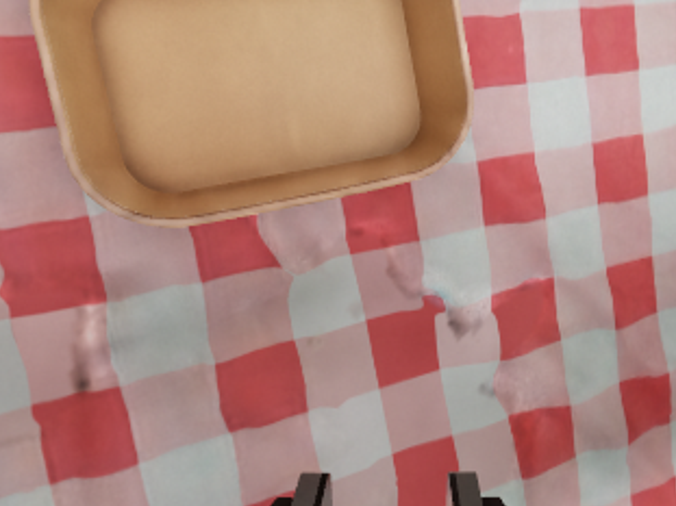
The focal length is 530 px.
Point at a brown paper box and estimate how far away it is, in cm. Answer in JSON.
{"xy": [340, 27], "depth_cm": 26.3}
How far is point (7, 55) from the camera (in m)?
0.224
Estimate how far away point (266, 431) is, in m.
0.272
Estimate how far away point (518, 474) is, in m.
0.325
